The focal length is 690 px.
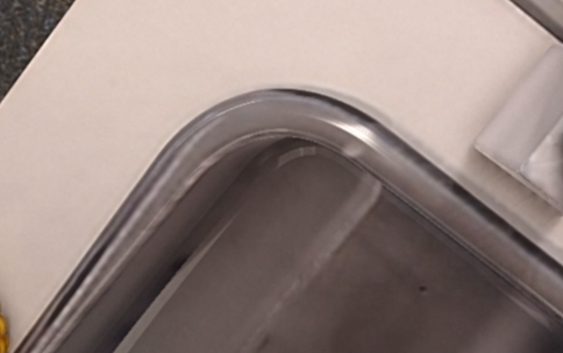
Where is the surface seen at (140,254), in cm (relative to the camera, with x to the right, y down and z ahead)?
(-4.2, 2.4, 22.6)

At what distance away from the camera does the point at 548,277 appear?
0.648 feet

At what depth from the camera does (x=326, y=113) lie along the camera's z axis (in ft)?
0.66

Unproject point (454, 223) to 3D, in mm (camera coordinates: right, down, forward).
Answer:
(51, 14, 200)

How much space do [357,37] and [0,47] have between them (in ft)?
2.30

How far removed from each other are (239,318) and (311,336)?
1.18 inches

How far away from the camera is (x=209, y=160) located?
21.0 centimetres

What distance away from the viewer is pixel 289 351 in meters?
0.29

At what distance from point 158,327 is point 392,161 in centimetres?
14.1

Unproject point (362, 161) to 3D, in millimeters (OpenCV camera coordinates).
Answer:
(24, -4, 202)

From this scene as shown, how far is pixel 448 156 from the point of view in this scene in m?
0.20

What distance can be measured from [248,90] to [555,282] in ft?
0.35

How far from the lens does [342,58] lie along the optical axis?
20.3 cm

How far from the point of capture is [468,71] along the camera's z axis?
0.20 m

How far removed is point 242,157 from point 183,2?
2.30 inches

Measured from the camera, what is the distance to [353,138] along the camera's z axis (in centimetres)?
20.0

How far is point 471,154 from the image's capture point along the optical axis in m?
0.20

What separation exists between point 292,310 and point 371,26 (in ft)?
0.43
